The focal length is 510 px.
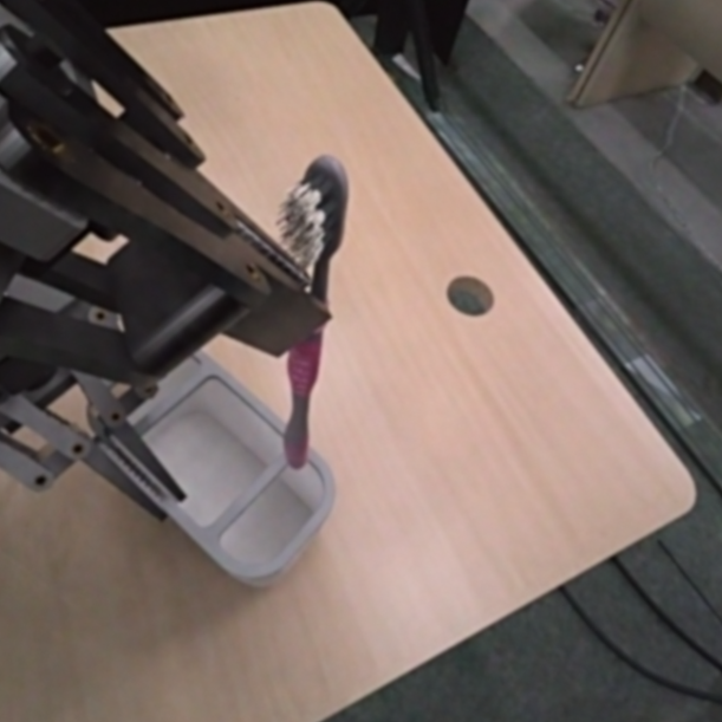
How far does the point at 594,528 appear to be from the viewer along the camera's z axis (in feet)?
1.375

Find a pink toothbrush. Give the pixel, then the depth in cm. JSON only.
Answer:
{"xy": [324, 187], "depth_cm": 12.5}

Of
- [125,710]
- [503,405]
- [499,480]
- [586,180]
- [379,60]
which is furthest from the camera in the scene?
[379,60]

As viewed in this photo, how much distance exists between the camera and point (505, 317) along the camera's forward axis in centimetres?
50.4

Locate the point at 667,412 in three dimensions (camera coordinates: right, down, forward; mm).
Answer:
(669, 111, 1150)

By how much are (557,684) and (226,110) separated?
1022mm

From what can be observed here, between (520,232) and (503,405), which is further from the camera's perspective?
(520,232)

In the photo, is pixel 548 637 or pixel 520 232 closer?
pixel 548 637

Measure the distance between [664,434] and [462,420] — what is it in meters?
0.910

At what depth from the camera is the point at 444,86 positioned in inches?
64.91

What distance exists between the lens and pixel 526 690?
88.8 cm

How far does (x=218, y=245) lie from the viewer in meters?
0.090

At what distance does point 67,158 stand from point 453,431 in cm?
40.7

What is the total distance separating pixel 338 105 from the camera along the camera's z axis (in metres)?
0.626

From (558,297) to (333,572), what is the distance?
1.092 metres

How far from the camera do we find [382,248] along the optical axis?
525 millimetres

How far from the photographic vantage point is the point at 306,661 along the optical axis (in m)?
0.351

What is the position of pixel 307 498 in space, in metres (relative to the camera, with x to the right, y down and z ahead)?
(-0.040, 0.100, 0.381)
